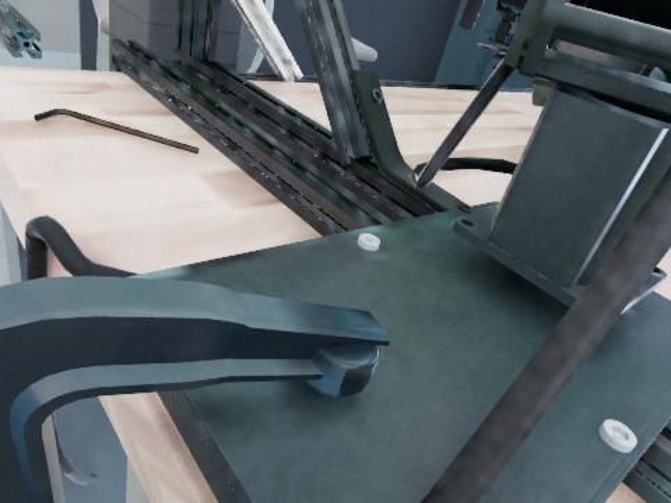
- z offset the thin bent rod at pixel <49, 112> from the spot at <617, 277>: 22 centimetres
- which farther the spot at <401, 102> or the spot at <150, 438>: the spot at <401, 102>
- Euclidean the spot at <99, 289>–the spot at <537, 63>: 14 centimetres
